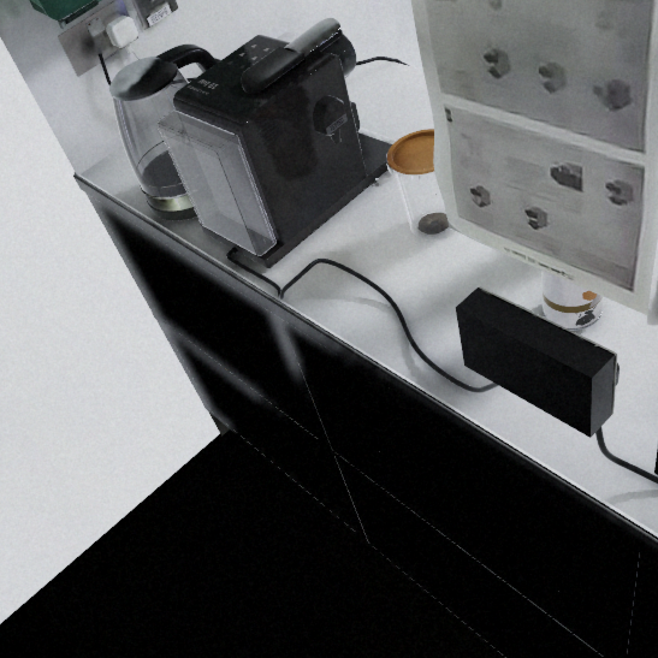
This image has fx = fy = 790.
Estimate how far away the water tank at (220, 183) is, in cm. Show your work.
True size ≈ 21.9 cm
Edges: (190, 115), (251, 252)
Size in pixels = √((251 − 190)² + (252 − 115)²) = 150 px
Depth = focal length × true size ÷ size in pixels = 790 × 21.9 ÷ 150 = 115.3 cm
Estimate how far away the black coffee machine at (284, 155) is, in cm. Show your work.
True size ≈ 30.1 cm
Edges: (241, 45), (314, 231)
Size in pixels = √((314 − 241)² + (231 − 45)²) = 200 px
Depth = focal length × true size ÷ size in pixels = 790 × 30.1 ÷ 200 = 118.9 cm
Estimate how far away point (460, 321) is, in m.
0.745
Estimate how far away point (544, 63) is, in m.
0.514
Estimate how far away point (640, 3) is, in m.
0.436
